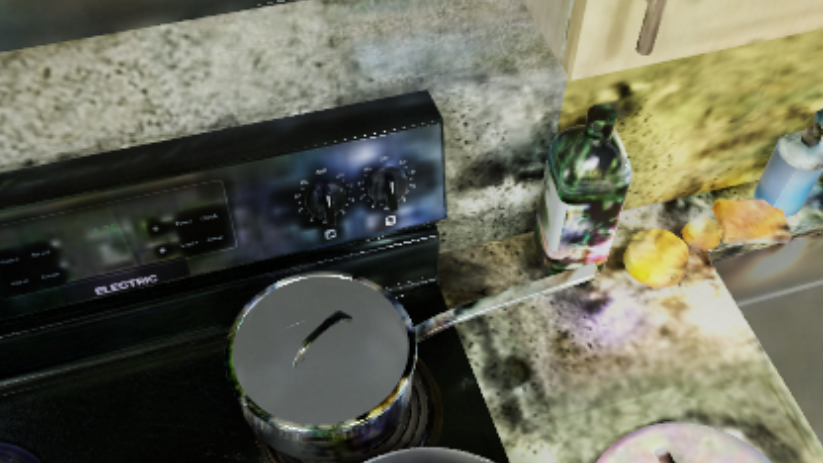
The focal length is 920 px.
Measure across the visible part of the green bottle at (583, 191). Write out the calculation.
True span ~ 11.6 cm
Opposite edges: (542, 184), (624, 199)
Span in the image = sqrt((624 - 542)**2 + (199 - 184)**2) = 83 px
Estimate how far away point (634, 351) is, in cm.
125.4
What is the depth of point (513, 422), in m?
1.187
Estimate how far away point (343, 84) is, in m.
1.024
